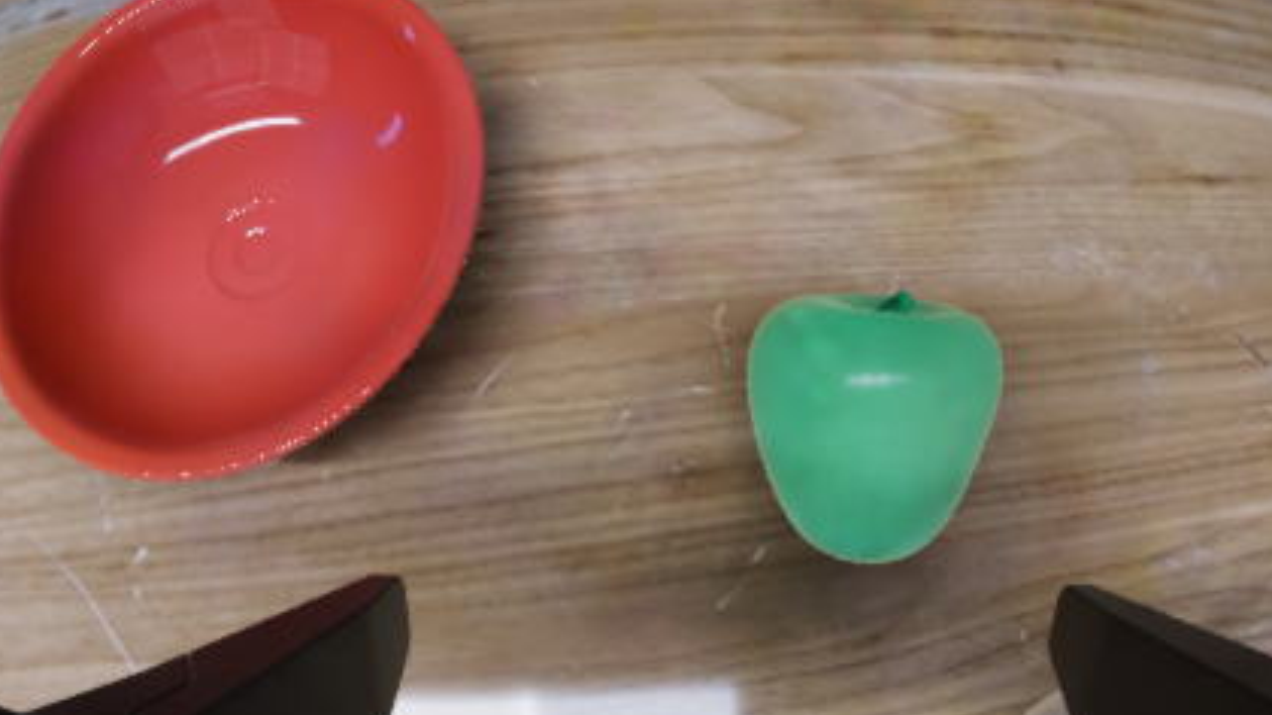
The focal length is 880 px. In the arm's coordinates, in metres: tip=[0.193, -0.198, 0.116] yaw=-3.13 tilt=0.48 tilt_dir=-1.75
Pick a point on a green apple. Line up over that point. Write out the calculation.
Green apple: at (861, 486)
Going straight down, the gripper lands at: (647, 602)
Gap right in the image ≈ 0.047 m
Gap up in the image ≈ 0.030 m
Image right, in the arm's axes = (cos(yaw), sin(yaw)) = (cos(-3.13), sin(-3.13)) = (-1.000, -0.012)
Image up, in the arm's axes = (-sin(yaw), cos(yaw)) = (0.012, -1.000)
Move = gap right * image right + gap up * image up = 0.047 * (-1.000, -0.012) + 0.030 * (0.012, -1.000) = (-0.047, -0.031) m
Target = tip + move = (0.193, -0.198) + (-0.047, -0.031) = (0.146, -0.229) m
Length of the move = sqrt((-0.047)^2 + (-0.031)^2) = 0.056 m
Lined up to begin with (within 0.02 m)? 0.056 >= 0.02, so no
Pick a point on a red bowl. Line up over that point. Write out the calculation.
Red bowl: at (322, 149)
Going straight down, the gripper lands at: (647, 602)
Gap right in the image ≈ -0.111 m
Gap up in the image ≈ 0.140 m
Image right, in the arm's axes = (cos(yaw), sin(yaw)) = (cos(-3.13), sin(-3.13)) = (-1.000, -0.012)
Image up, in the arm's axes = (-sin(yaw), cos(yaw)) = (0.012, -1.000)
Move = gap right * image right + gap up * image up = -0.111 * (-1.000, -0.012) + 0.140 * (0.012, -1.000) = (0.113, -0.139) m
Target = tip + move = (0.193, -0.198) + (0.113, -0.139) = (0.306, -0.337) m
Length of the move = sqrt(0.113^2 + (-0.139)^2) = 0.179 m
Lined up to begin with (within 0.02 m)? 0.179 >= 0.02, so no
